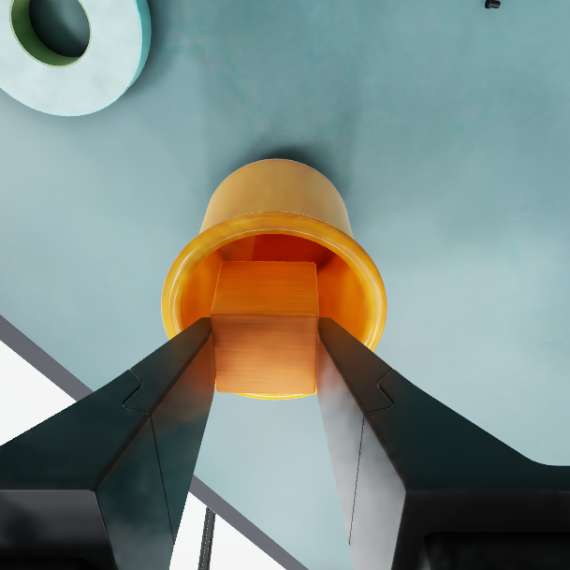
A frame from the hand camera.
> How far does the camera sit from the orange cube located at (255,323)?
About 13.3 cm
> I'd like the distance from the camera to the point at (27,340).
About 23.6 cm
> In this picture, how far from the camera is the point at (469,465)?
About 7.7 cm
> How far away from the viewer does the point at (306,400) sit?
About 25.3 cm
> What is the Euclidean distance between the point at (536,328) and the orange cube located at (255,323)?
About 14.7 cm
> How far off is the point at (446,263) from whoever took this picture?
About 21.6 cm
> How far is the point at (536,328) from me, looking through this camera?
About 23.2 cm
